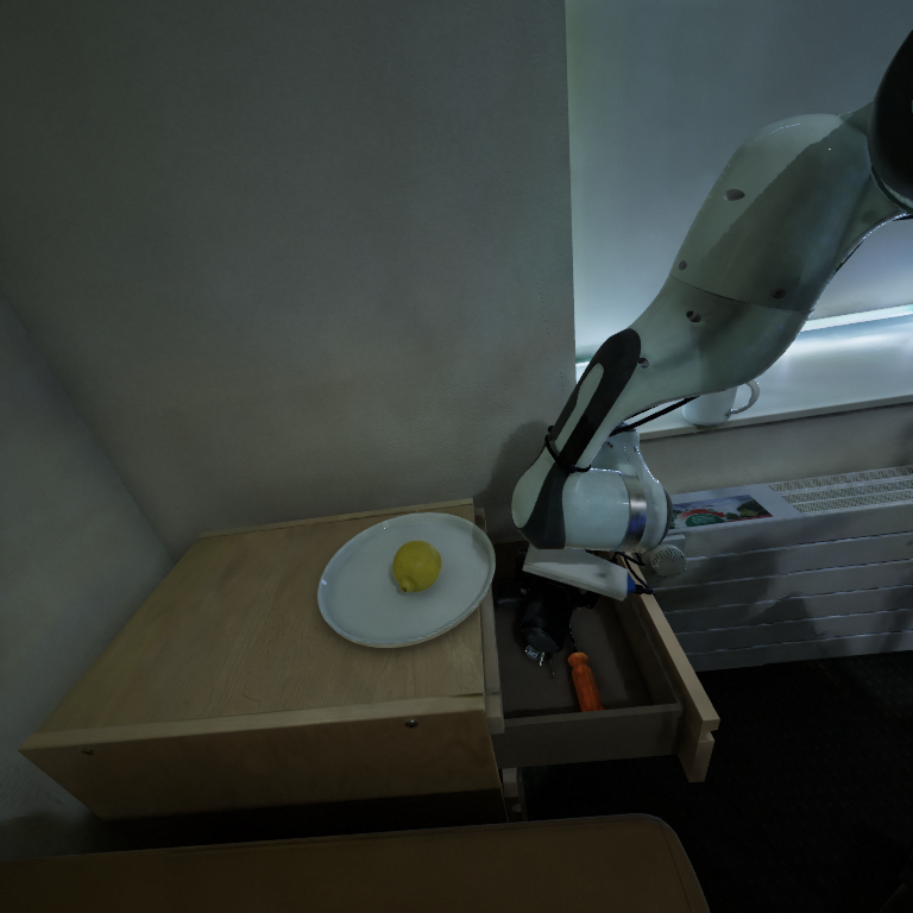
Length of the straight line joining the yellow lemon seen at 417,562 and the orange screwdriver seen at 586,692? Answer in a sentence.
Answer:
I'd say 30.0 cm.
Find the true width of the yellow lemon seen at 417,562. Tell me briefly.
Answer:
Maybe 6.9 cm.
